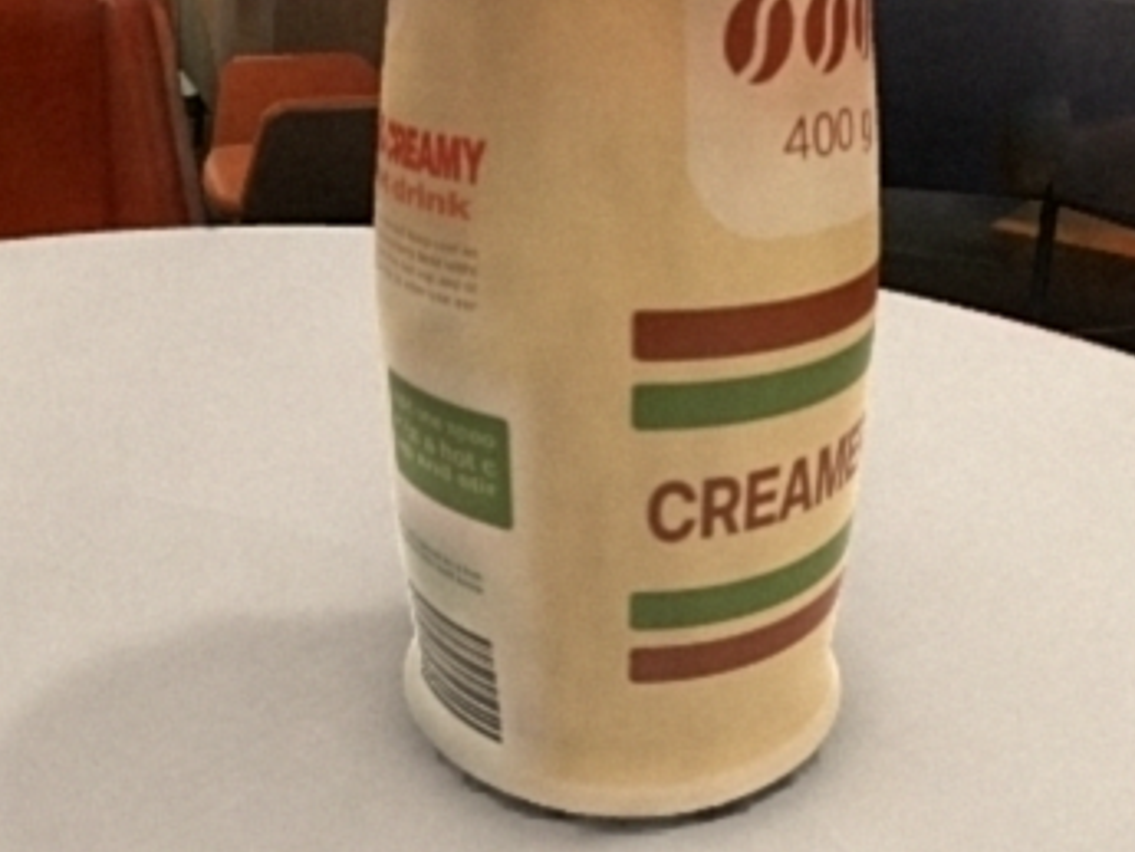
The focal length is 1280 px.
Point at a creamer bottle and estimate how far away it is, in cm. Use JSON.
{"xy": [682, 136], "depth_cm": 14.1}
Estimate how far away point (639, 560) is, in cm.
16.2
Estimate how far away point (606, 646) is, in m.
0.169
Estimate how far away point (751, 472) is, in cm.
16.0
